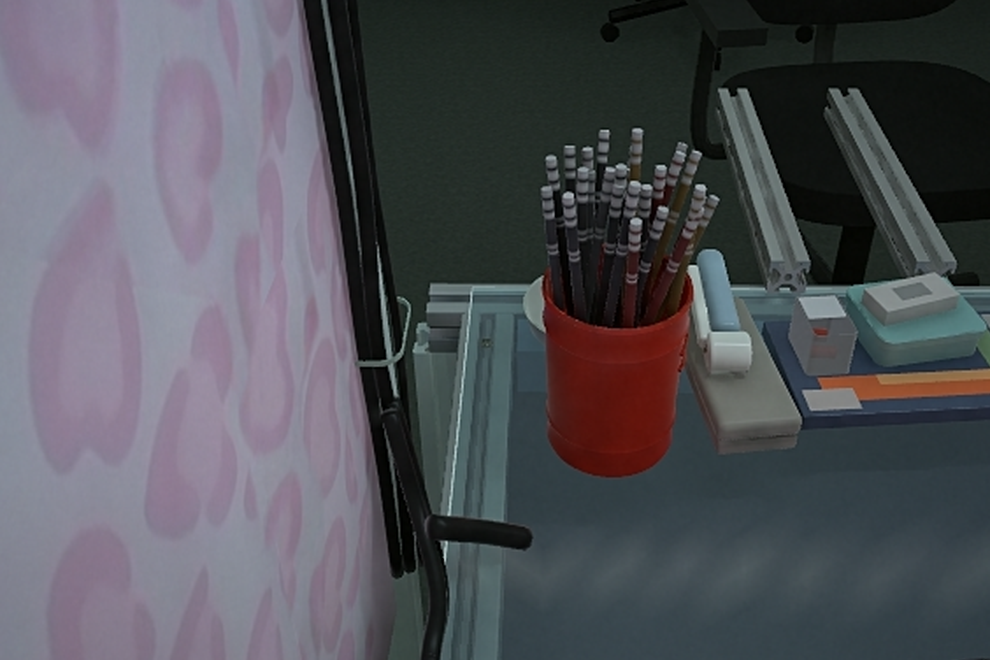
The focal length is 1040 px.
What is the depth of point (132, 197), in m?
0.26
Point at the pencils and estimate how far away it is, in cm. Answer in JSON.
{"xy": [632, 281], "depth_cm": 55.0}
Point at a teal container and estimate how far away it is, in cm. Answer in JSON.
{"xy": [962, 329], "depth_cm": 69.8}
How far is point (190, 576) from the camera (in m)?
0.30
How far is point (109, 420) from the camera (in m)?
0.25
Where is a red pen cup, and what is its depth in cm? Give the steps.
Location: (587, 364)
Opposite edges: (546, 371), (679, 376)
Span in pixels = sqrt((679 - 546)^2 + (376 - 371)^2) = 133 px
Real span ≈ 7.9 cm
Distance = focal length * real span / span in pixels = 1040 * 7.9 / 133 = 61.8 cm
